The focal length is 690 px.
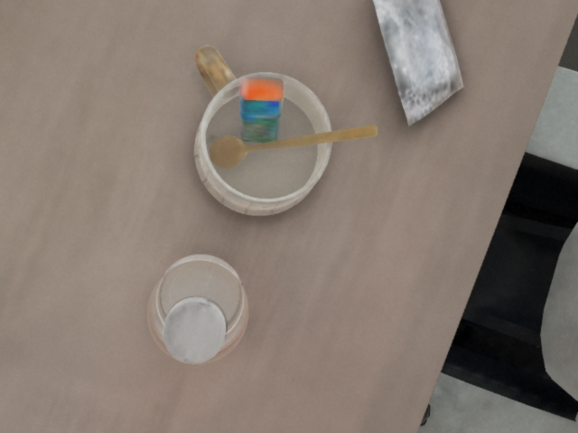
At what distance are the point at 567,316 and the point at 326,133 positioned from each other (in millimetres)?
212

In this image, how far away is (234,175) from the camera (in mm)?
486

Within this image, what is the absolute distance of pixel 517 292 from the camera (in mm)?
973

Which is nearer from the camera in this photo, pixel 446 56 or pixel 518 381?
pixel 446 56

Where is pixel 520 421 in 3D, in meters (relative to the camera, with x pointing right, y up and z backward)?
(0.303, -0.269, -0.907)

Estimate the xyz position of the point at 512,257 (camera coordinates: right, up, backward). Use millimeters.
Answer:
(318, -58, -987)

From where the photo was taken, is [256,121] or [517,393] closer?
[256,121]

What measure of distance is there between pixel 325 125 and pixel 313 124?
4.3 cm

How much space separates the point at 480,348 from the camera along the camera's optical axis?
112.1cm

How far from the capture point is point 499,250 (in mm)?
994

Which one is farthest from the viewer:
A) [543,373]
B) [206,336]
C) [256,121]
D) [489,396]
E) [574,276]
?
[543,373]

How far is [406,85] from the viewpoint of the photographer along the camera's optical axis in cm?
48.2

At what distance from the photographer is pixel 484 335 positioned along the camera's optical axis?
1.128 m

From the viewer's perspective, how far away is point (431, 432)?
2.893ft

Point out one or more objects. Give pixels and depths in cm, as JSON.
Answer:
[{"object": "white packet", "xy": [405, 43], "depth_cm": 48.0}, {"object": "light brown spoon", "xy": [225, 153], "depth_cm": 48.0}]

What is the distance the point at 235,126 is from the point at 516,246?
2.050ft

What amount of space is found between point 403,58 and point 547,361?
0.244 meters

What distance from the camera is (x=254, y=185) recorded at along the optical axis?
19.19 inches
